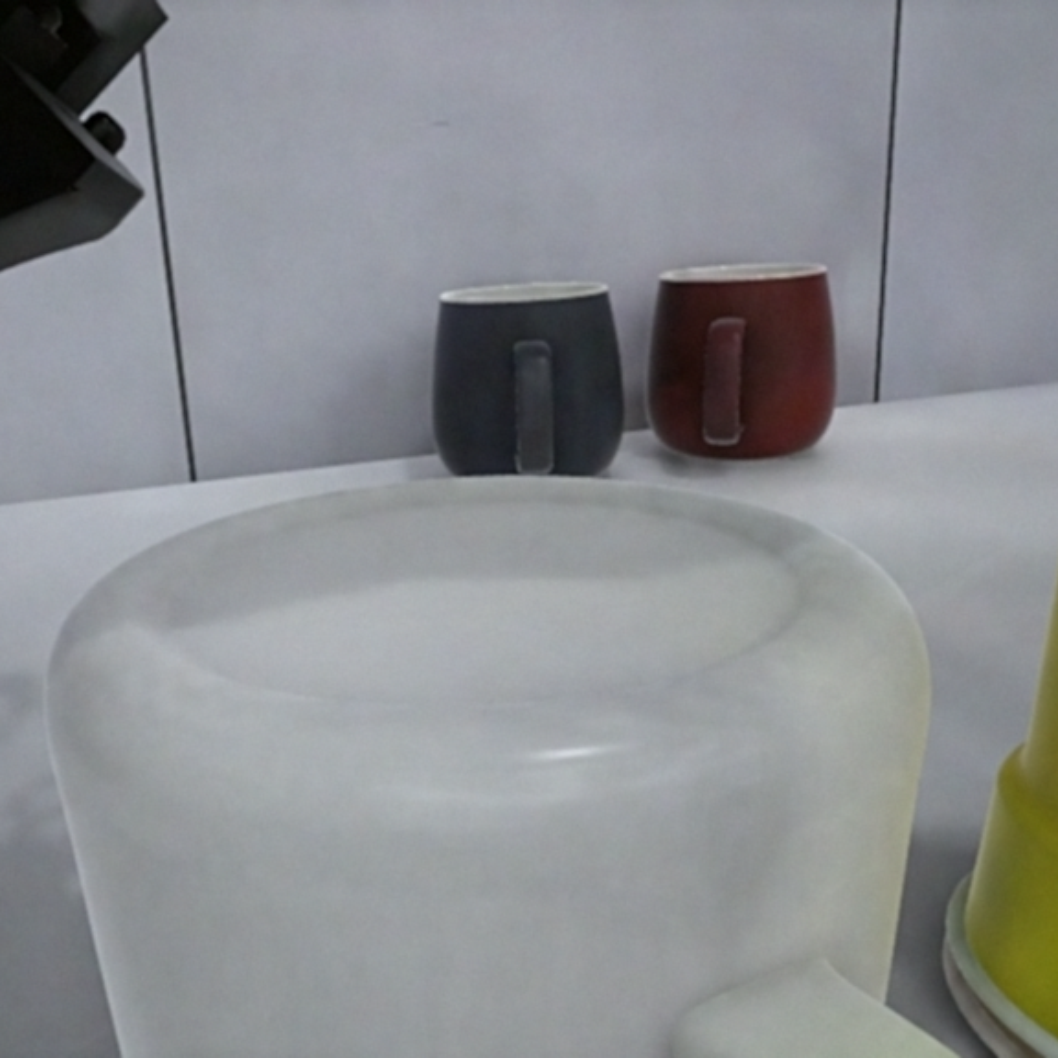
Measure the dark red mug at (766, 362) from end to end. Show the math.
Physical size: about 8.8 cm
Endpoints: (646, 362), (837, 362)
Apparent size = 837 - 646 = 191 px
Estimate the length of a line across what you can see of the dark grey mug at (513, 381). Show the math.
Physical size: about 8.7 cm
Endpoints: (432, 381), (622, 381)
Apparent size = 622 - 432 = 190 px
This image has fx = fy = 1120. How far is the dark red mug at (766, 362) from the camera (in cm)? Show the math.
Distance from the camera = focal length * physical size / apparent size = 1120 * 8.8 / 191 = 51.6 cm
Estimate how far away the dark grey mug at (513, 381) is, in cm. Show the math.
Distance from the camera = focal length * physical size / apparent size = 1120 * 8.7 / 190 = 51.3 cm
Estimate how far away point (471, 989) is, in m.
0.086
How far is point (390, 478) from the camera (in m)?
0.563
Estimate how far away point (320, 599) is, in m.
0.122
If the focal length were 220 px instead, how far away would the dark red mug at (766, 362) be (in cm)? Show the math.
Distance from the camera = focal length * physical size / apparent size = 220 * 8.8 / 191 = 10.1 cm
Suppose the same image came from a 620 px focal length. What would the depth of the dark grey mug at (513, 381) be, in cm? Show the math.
Distance from the camera = focal length * physical size / apparent size = 620 * 8.7 / 190 = 28.4 cm
